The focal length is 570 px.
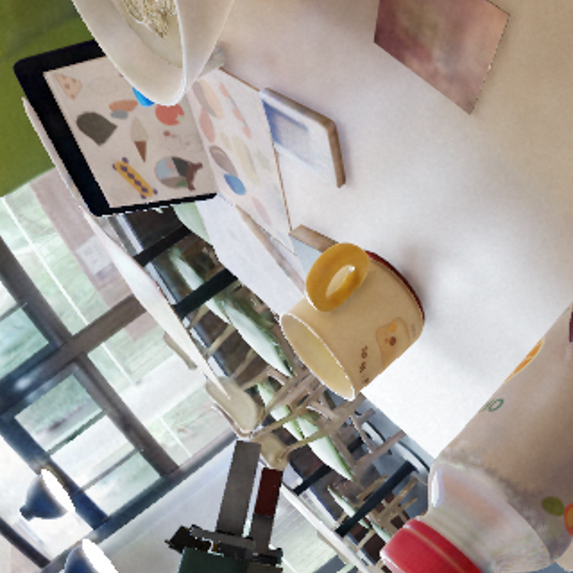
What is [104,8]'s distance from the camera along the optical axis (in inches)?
14.81

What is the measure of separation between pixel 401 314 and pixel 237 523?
0.21 meters

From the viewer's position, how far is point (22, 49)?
3.251 ft

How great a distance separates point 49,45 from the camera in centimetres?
102.4

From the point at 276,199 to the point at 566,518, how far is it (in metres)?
0.45

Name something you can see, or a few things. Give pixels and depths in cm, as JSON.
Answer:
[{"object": "cream mug", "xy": [342, 326], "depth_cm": 43.8}, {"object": "bottle", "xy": [572, 457], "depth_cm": 16.6}, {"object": "reddish-brown square", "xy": [416, 13], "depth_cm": 26.1}]

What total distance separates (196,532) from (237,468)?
5.6 cm

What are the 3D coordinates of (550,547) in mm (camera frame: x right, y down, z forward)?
(85, 88, 160)

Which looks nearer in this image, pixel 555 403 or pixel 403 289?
pixel 555 403

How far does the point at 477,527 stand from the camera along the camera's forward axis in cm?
16.8

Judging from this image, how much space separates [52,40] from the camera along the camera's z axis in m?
1.02

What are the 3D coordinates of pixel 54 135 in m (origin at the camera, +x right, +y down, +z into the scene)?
(-0.280, -0.176, 0.625)

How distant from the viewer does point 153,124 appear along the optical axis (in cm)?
61.9

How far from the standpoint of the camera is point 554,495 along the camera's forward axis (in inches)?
6.36

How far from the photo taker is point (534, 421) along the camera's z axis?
0.18 m

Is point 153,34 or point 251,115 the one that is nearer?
point 153,34

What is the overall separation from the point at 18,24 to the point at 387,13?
96.6 centimetres
